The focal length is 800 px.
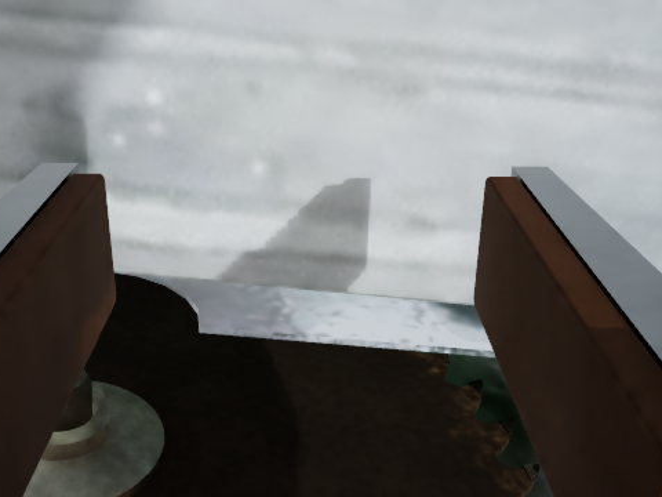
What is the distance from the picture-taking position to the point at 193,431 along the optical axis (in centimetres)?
22.1

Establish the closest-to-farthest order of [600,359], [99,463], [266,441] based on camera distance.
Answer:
[600,359] < [99,463] < [266,441]

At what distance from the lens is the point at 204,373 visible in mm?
246

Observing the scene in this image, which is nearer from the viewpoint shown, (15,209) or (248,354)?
(15,209)

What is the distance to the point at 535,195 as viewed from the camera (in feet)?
0.25

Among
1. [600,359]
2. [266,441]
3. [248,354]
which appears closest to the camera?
[600,359]

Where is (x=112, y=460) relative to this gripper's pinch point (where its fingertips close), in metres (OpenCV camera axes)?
(-0.051, 0.054, 0.111)

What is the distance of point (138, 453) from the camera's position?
0.20 metres

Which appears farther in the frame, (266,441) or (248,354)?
(248,354)

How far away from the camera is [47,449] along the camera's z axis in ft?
0.63

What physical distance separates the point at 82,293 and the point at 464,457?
0.561 ft

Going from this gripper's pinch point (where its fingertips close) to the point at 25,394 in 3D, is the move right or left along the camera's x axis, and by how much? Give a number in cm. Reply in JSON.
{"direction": "left", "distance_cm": 1.9}

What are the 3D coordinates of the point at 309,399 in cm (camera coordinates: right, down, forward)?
(-0.6, 4.6, 24.0)

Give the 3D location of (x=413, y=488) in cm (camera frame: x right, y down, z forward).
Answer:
(2.2, 6.3, 21.1)

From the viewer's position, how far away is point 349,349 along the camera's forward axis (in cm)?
26.8

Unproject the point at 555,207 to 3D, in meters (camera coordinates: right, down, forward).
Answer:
(0.020, -0.004, 0.073)

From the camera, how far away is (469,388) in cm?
25.5

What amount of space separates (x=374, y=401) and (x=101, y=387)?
0.266 ft

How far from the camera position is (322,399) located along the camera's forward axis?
241 mm

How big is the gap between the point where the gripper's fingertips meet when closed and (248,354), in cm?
17.7

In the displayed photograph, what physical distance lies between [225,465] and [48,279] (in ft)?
0.51

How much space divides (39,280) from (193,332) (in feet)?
0.68

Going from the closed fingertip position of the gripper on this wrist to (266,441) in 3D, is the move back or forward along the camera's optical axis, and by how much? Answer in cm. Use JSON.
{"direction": "forward", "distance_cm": 13.5}

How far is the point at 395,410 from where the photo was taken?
0.24 m

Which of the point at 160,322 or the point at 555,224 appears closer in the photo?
the point at 555,224
